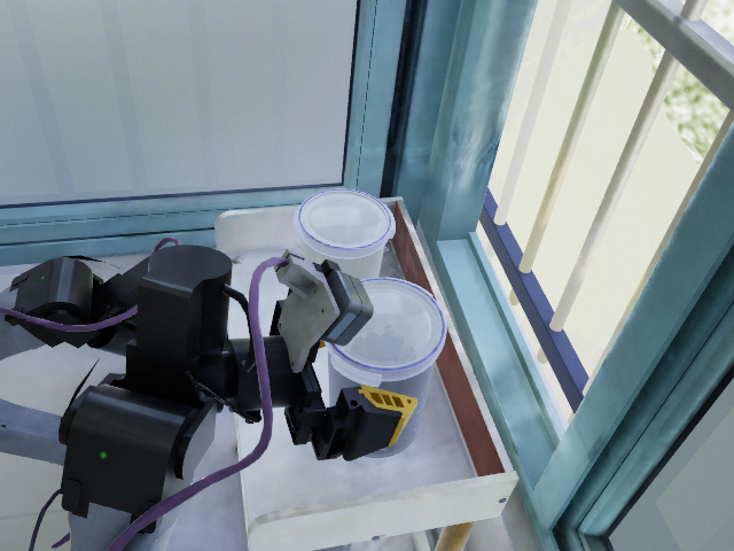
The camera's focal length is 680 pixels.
Question: How far is the clear jar seen at (x=346, y=370) from me, looking through this camera?
Answer: About 51 cm

Question: Depth of the teal window seen at (x=694, y=245) from the viewer?
Answer: About 47 cm

Question: Range to the point at (x=502, y=57)?
Answer: About 84 cm

